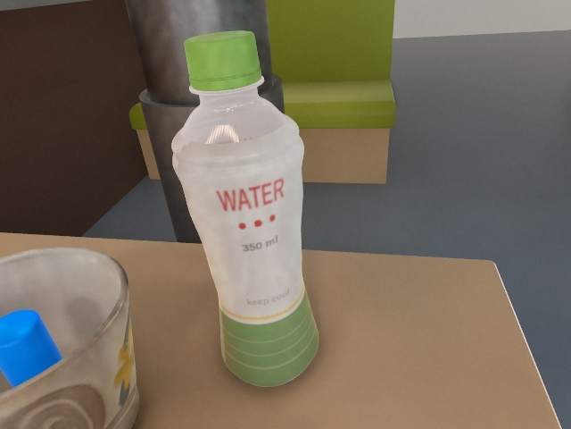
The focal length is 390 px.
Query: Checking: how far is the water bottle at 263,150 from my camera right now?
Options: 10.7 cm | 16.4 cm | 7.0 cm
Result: 16.4 cm
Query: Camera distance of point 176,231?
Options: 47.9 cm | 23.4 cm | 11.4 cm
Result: 47.9 cm
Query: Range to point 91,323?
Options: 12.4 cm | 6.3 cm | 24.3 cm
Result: 24.3 cm
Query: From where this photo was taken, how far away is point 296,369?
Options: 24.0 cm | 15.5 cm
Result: 24.0 cm
